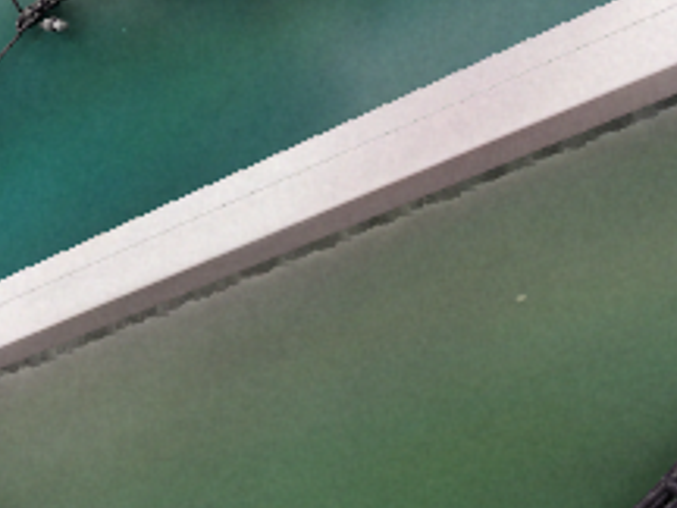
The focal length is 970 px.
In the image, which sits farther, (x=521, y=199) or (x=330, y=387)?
(x=330, y=387)

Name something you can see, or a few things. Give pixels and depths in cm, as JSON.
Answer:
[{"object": "white rail", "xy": [233, 224], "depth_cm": 41.2}]

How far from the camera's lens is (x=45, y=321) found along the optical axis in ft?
1.533

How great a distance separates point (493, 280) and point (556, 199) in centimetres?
3.6

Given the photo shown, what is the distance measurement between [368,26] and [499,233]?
0.134m

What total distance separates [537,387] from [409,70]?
15.5cm

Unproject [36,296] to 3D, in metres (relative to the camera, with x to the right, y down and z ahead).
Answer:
(-0.136, 0.019, 0.479)

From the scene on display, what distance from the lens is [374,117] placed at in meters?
0.384

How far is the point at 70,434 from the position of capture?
454 mm

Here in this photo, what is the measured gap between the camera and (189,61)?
1.656ft

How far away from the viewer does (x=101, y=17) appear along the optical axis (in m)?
0.573

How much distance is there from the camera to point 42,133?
0.564 metres

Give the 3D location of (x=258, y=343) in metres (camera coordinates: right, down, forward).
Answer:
(-0.031, 0.035, 0.402)

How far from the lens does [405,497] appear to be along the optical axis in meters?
0.333

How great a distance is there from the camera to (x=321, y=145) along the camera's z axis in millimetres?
397

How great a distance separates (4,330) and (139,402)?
90mm
